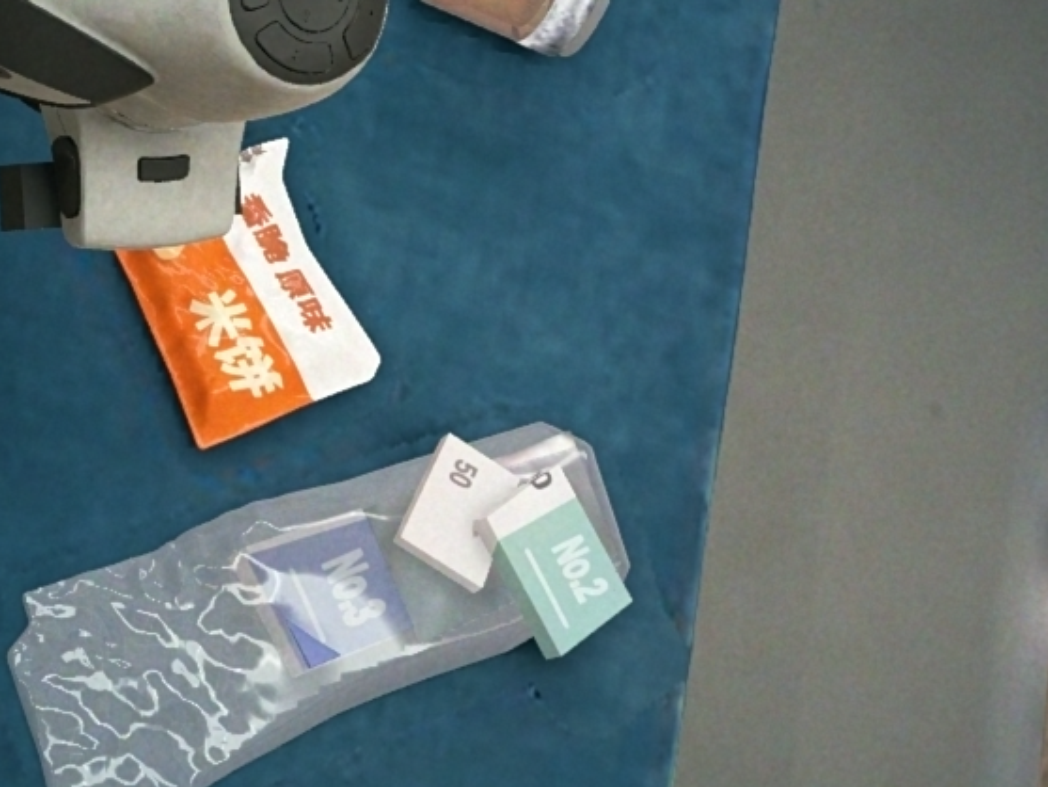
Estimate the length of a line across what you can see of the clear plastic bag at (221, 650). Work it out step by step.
Physical span ≈ 20.1 cm
Edges: (30, 727), (434, 566)
Span in the image = √((434 − 30)² + (727 − 566)²) = 435 px
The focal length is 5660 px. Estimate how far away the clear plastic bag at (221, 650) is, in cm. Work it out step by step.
Depth = focal length × physical span / span in the image = 5660 × 20.1 / 435 = 261.5 cm
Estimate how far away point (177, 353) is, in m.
2.537
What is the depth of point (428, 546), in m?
2.537
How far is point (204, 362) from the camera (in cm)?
253.2
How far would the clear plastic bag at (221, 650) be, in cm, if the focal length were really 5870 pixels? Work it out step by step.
Depth = focal length × physical span / span in the image = 5870 × 20.1 / 435 = 271.2 cm
